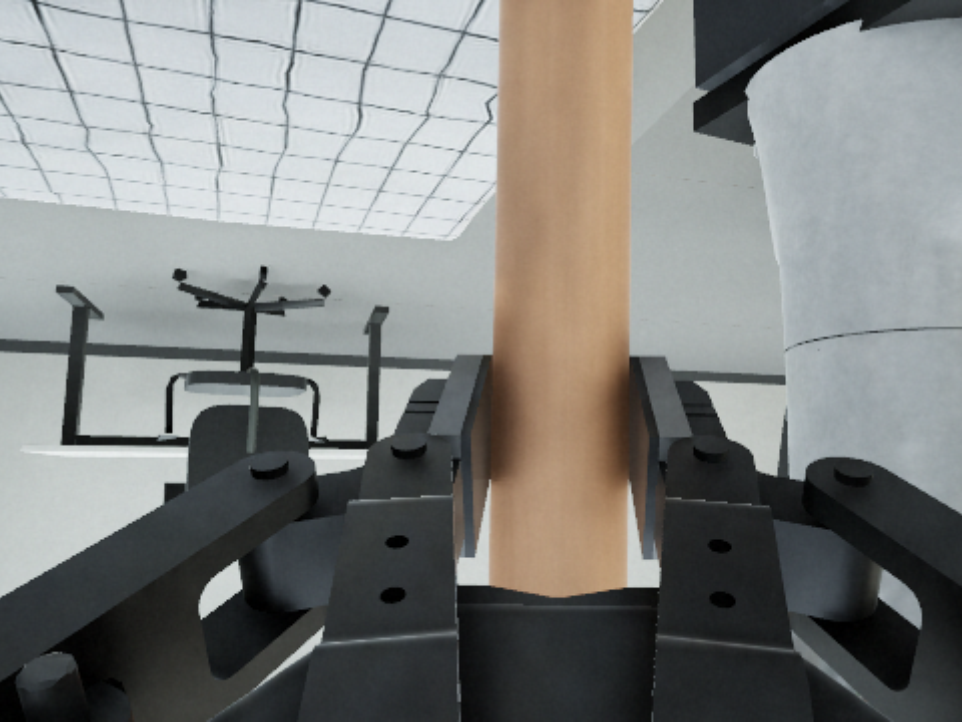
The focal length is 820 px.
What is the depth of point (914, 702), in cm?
9.8
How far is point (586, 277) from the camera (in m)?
0.147
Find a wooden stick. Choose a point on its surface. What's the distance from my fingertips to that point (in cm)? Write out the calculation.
Where the fingertips would meet: at (560, 415), depth ~ 15.6 cm
Wooden stick: at (540, 337), depth ~ 14.6 cm
Ahead = object depth - fingertip depth = 14.6 - 15.6 = -1.0 cm
Right of the fingertips ~ -0.4 cm
Down from the fingertips ~ -1.4 cm
Total distance = sqrt(ahead**2 + right**2 + down**2) = sqrt((-1.0)**2 + (-0.4)**2 + (-1.4)**2) = 1.8 cm
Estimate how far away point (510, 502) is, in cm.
14.8
